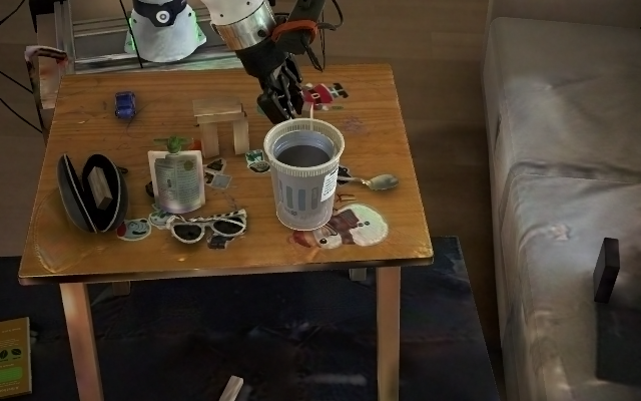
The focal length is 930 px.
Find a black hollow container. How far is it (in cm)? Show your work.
Pixel: (79, 216)
Edges: (60, 193), (127, 193)
Span in the image = 127 − 60 = 67 px
True span ≈ 9.9 cm
Depth = focal length × true span / span in the image = 930 × 9.9 / 67 = 137.4 cm
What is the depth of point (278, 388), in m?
1.85
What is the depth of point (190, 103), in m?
1.65
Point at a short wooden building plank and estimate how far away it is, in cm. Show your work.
Pixel: (232, 103)
Edges: (193, 108), (241, 104)
Span in the image = √((241 − 193)² + (108 − 104)²) = 48 px
True span ≈ 7.5 cm
Depth = focal length × true span / span in the image = 930 × 7.5 / 48 = 145.3 cm
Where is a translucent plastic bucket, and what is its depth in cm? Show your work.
Pixel: (290, 192)
Edges: (299, 118), (319, 227)
Span in the image = √((319 − 299)² + (227 − 118)²) = 111 px
True span ≈ 16.7 cm
Depth = focal length × true span / span in the image = 930 × 16.7 / 111 = 139.9 cm
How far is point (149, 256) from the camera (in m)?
1.38
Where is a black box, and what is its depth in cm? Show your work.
Pixel: (605, 286)
Edges: (597, 301), (616, 238)
Span in the image = √((616 − 597)² + (301 − 238)²) = 66 px
True span ≈ 14.7 cm
Depth = focal length × true span / span in the image = 930 × 14.7 / 66 = 207.1 cm
